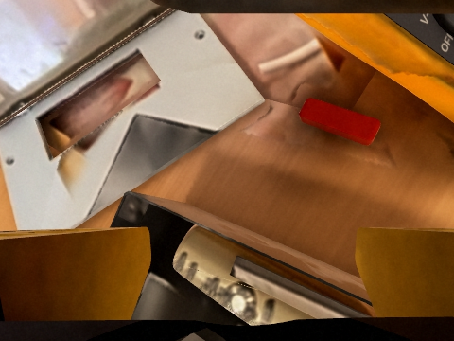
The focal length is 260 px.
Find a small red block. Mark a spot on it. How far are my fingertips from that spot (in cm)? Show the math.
Where the fingertips would meet: at (253, 240), depth ≈ 9.7 cm
Small red block: at (356, 131), depth ≈ 17.3 cm
Ahead = object depth − fingertip depth = 17.3 − 9.7 = 7.6 cm
Right of the fingertips ≈ 6.9 cm
Down from the fingertips ≈ -5.2 cm
Distance = √(ahead² + right² + down²) = √(7.6² + 6.9² + (-5.2)²) = 11.5 cm
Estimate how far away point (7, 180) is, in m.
0.268
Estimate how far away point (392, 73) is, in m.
0.126
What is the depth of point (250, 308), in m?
0.153
